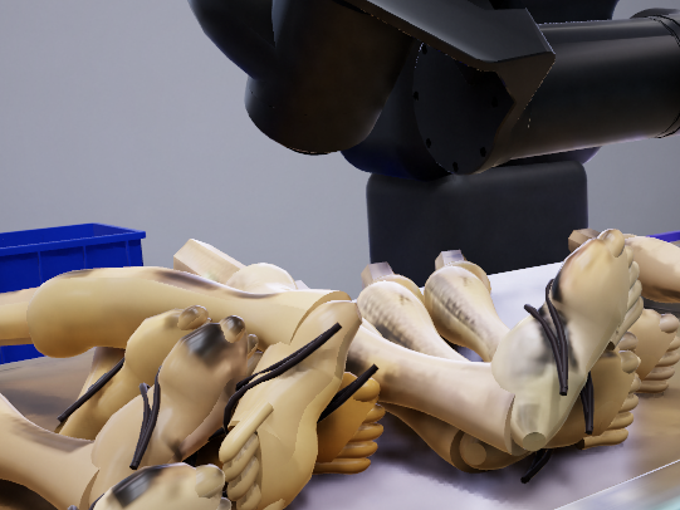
(1) Point (341, 401): more than 20 centimetres from the lens or not? True or false?
Solution: True.
(2) Report the depth value at point (588, 415). A rough figure will do. Don't use digits.
Solution: Twenty-five centimetres.
(3) Estimate the camera's range to point (175, 353). A rough figure will do. Don't use digits.
Solution: Twenty-six centimetres.
(4) Determine whether point (375, 96) is positioned farther from the camera than point (240, 476). True or false?
Solution: True.
(5) Judging from the image, how far is point (264, 509) from point (341, 401)? A rough figure will do. Don't use digits.
Solution: Four centimetres.
(6) 10 centimetres — is point (264, 509) closer than that to the camera? True or false?
Solution: False.
(7) Given 11 centimetres, is point (580, 377) nearer the camera than that? True or false?
Solution: False.
